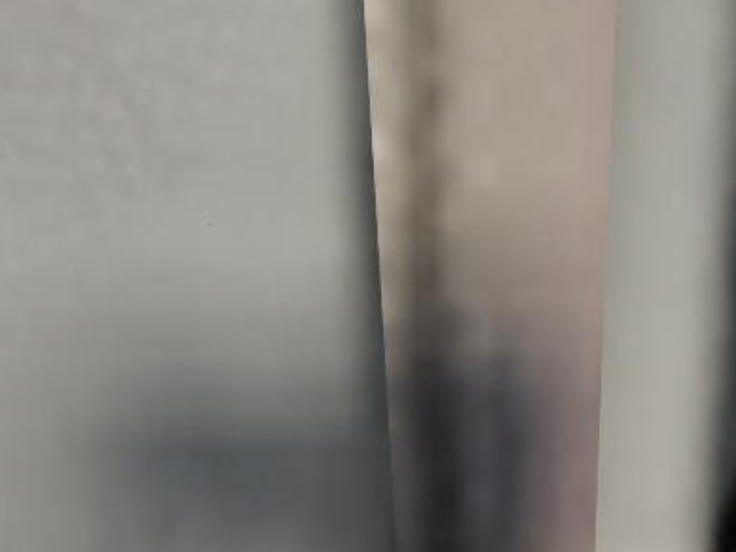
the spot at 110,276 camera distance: 11.9 cm
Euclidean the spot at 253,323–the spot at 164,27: 3.0 cm
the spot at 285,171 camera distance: 11.4 cm
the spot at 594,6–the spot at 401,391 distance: 3.1 cm
